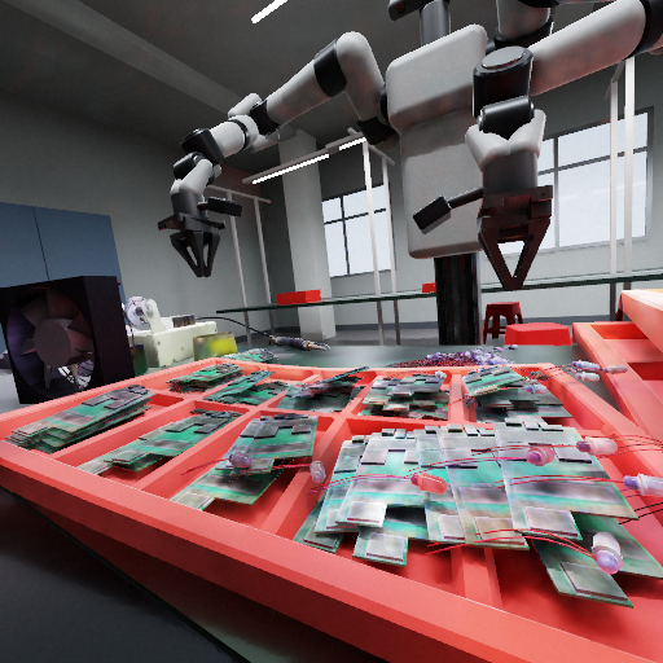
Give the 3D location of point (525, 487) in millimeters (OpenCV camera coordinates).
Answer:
(77, 62, 128)

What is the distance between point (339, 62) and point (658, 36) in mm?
515

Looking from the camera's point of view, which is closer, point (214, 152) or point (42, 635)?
point (42, 635)

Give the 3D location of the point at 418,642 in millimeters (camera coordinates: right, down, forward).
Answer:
(23, 83, 86)

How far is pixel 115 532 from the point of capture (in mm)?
138

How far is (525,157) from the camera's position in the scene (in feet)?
1.149

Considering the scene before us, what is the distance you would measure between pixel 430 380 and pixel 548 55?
1.341ft

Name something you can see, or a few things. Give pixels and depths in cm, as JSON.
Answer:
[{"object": "black fan", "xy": [75, 321], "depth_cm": 33.3}, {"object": "circuit boards", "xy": [449, 455], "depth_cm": 15.7}, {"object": "green circuit board", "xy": [89, 408], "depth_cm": 24.7}]

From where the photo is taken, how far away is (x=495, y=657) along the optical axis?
0.079 m

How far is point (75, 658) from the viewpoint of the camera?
113mm

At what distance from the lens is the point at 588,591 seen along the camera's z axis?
96mm

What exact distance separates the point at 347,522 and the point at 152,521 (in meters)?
0.077

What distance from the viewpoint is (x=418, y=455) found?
0.546 feet

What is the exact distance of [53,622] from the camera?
0.417 ft

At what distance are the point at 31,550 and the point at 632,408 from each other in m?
0.348

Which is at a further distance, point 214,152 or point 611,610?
point 214,152

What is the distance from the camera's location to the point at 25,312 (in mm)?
349

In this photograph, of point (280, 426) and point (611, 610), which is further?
point (280, 426)
